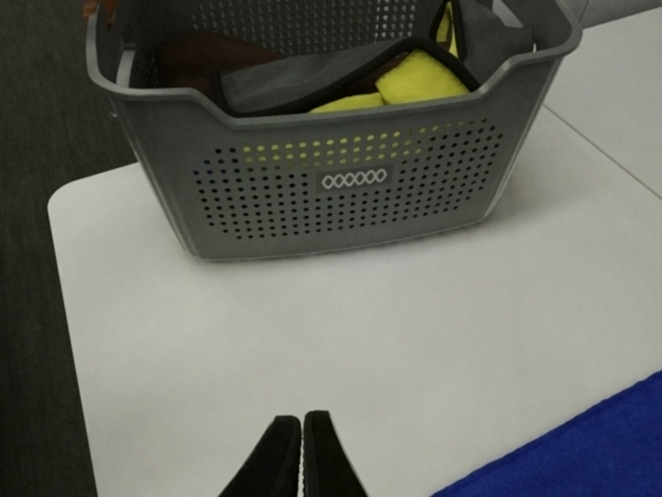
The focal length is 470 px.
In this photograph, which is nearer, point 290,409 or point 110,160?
point 290,409

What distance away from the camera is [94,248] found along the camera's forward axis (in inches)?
18.39

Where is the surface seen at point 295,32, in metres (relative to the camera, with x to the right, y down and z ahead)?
(-0.041, -0.249, 0.543)

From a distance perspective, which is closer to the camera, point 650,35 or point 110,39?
point 110,39

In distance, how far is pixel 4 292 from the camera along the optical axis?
1.31m

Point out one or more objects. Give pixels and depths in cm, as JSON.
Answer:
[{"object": "grey perforated basket", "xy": [169, 149], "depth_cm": 33.9}]

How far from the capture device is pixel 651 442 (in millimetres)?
356

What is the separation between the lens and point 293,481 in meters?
0.10

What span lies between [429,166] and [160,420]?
29.4cm

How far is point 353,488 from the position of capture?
0.271 ft

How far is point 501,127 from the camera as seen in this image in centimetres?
37.9

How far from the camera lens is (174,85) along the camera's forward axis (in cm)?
43.3

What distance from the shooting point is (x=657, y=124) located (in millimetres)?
592

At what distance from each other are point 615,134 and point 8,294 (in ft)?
4.79

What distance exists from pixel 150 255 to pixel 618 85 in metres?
0.64

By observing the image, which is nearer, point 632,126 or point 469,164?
point 469,164

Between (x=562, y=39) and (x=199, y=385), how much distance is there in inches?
15.57

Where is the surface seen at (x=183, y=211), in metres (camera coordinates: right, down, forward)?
(-0.123, -0.030, 0.394)
